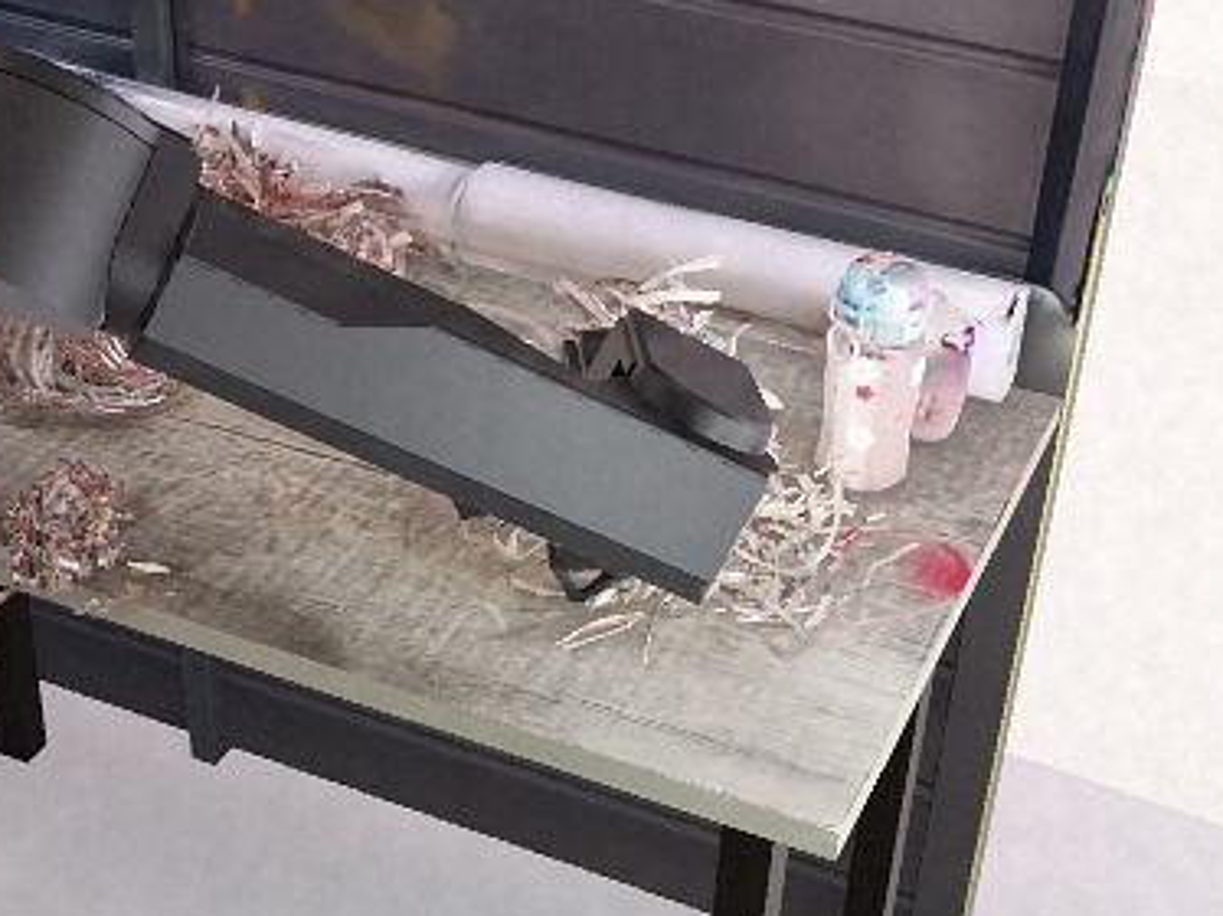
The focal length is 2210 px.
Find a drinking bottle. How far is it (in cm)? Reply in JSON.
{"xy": [874, 430], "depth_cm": 172.0}
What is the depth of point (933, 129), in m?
1.835
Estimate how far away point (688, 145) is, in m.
1.943
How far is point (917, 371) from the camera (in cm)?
170.2
